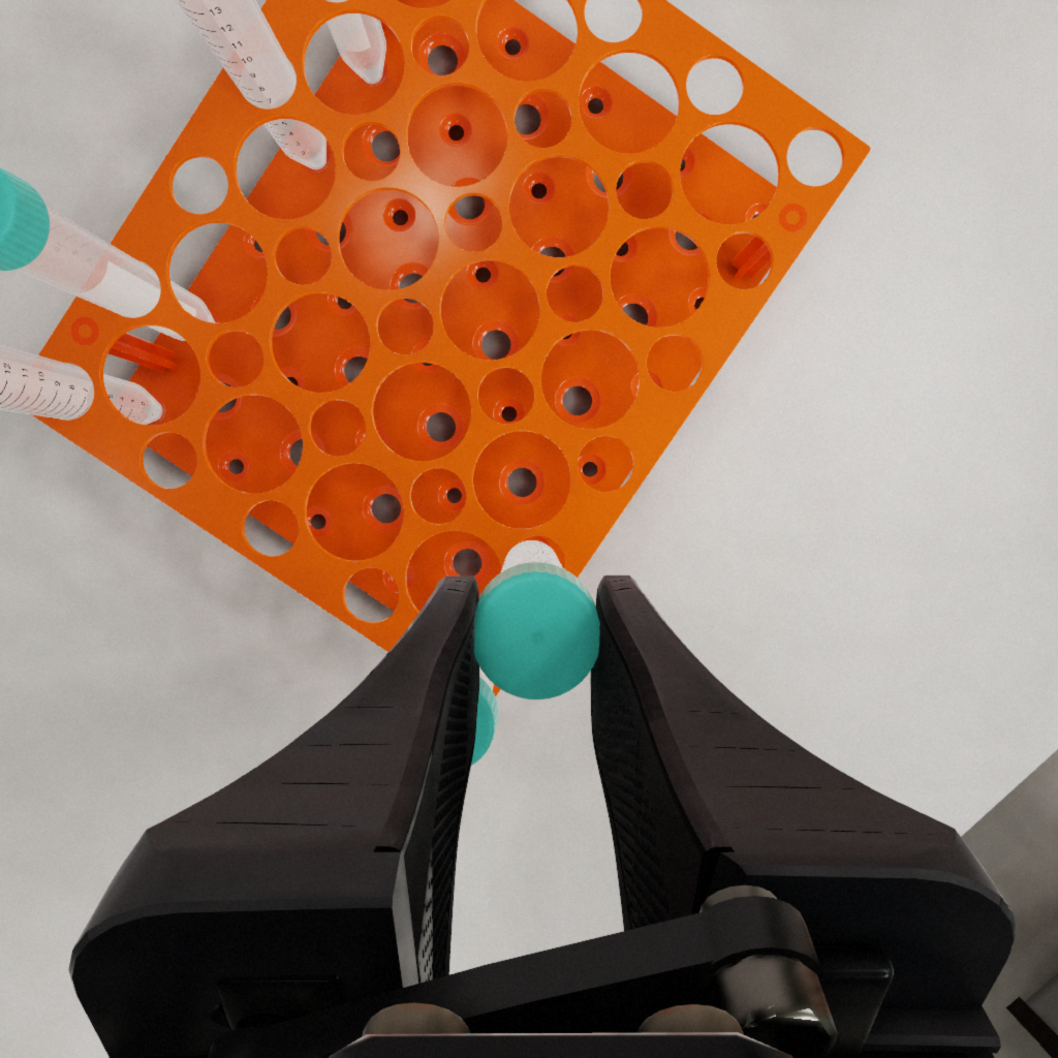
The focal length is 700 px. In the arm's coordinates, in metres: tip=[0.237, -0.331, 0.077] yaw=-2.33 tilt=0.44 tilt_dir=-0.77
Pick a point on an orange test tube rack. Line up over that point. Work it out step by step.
Orange test tube rack: pixel (340, 445)
Spot straight below the gripper: (530, 560)
Offset right in the image ≈ -0.068 m
Offset up in the image ≈ 0.039 m
Image right, in the arm's axes = (cos(yaw), sin(yaw)) = (cos(-2.33), sin(-2.33)) = (-0.688, -0.725)
Image up, in the arm's axes = (-sin(yaw), cos(yaw)) = (0.725, -0.688)
Move = offset right × image right + offset up × image up = -0.068 × (-0.688, -0.725) + 0.039 × (0.725, -0.688) = (0.075, 0.022) m
Goal = tip + move = (0.237, -0.331) + (0.075, 0.022) = (0.312, -0.309) m
Length of the move = √(0.075² + 0.022²) = 0.078 m
Already lined up (within 0.02 m)? 0.078 ≥ 0.02, so no
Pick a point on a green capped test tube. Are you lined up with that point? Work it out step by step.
Green capped test tube: pixel (52, 387)
Spot straight below the gripper: (530, 560)
Offset right in the image ≈ -0.130 m
Offset up in the image ≈ 0.050 m
Image right, in the arm's axes = (cos(yaw), sin(yaw)) = (cos(-2.33), sin(-2.33)) = (-0.688, -0.725)
Image up, in the arm's axes = (-sin(yaw), cos(yaw)) = (0.725, -0.688)
Move = offset right × image right + offset up × image up = -0.130 × (-0.688, -0.725) + 0.050 × (0.725, -0.688) = (0.126, 0.060) m
Goal = tip + move = (0.237, -0.331) + (0.126, 0.060) = (0.363, -0.271) m
Length of the move = √(0.126² + 0.060²) = 0.140 m
Lined up (within 0.02 m)? 0.140 ≥ 0.02, so no
